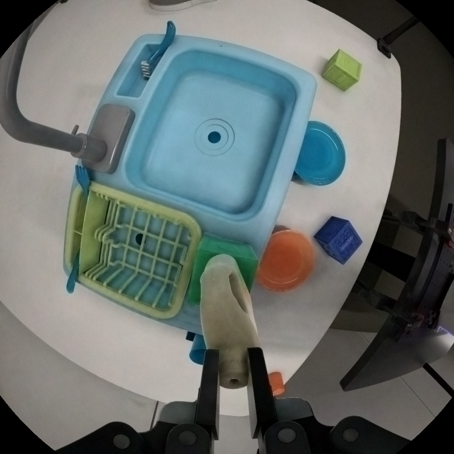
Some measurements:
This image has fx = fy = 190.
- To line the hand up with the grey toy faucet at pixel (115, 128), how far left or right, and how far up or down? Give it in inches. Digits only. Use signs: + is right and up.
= [-5.1, 6.0]
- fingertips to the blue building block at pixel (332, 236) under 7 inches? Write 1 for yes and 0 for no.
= 0
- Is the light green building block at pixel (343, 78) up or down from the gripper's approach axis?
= up
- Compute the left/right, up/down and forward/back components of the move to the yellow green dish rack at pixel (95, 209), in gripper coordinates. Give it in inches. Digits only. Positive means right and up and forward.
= [-7.0, 2.3, 6.2]
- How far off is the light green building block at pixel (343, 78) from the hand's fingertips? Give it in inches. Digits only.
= 16.8
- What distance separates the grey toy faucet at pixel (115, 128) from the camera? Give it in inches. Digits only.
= 6.9
